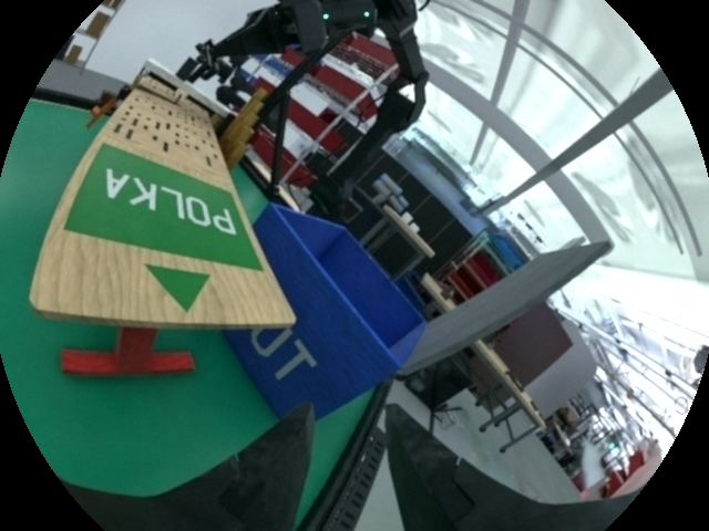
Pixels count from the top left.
Is the box at column 358, row 343 nearer than 9 cm to the camera or not?

No.

What depth does the camera see the polka board at column 109, row 241 at, in cm? Roughly is fine.

Approximately 6 cm.

Measure how far the box at column 358, row 343 and the polka board at column 109, row 241 are from each other. Answer in cm. Roughly is fine.

Approximately 16 cm.

